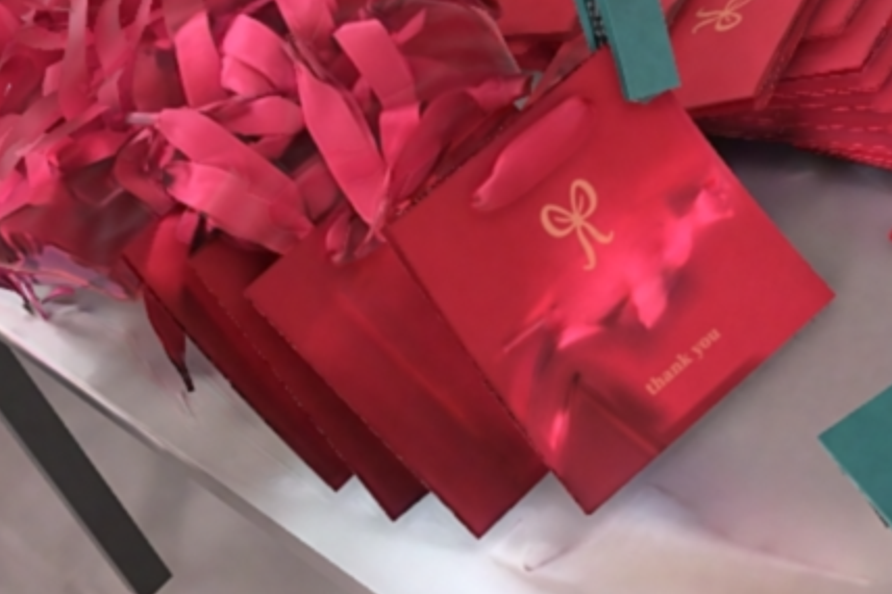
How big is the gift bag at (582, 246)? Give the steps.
Actual size: about 14.2 cm
Opposite edges: (493, 135), (712, 407)
Apparent size = sqrt((712 - 493)^2 + (407 - 135)^2) = 349 px
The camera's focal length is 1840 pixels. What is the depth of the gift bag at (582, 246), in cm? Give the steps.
Distance from the camera = focal length * actual size / apparent size = 1840 * 14.2 / 349 = 74.9 cm
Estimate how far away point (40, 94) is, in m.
0.972
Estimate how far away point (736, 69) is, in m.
0.808
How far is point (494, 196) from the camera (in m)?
0.711
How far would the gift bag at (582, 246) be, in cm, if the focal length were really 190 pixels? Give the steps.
Distance from the camera = focal length * actual size / apparent size = 190 * 14.2 / 349 = 7.7 cm
